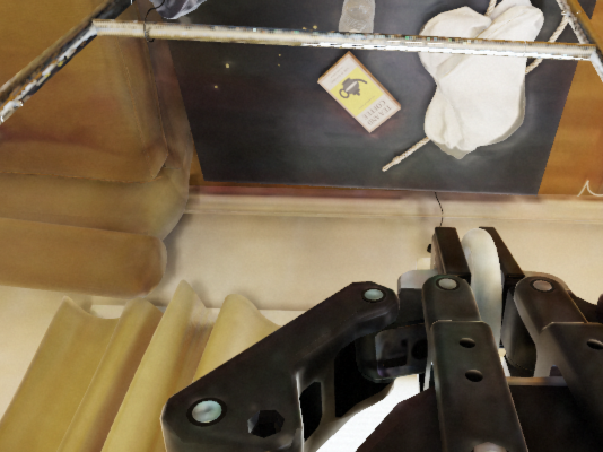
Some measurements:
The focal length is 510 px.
Operator: Judging by the image, how wide do you think the yellow rectangular block at <358, 90> is? Measure in cm. Digits only.
Robot: 10.2
Operator: How long is the yellow rectangular block at <358, 90>? Measure in cm. Digits only.
Robot: 17.7
Operator: Give the depth of the yellow rectangular block at <358, 90> relative to the camera. Measure in cm. Digits only.
Robot: 116.8
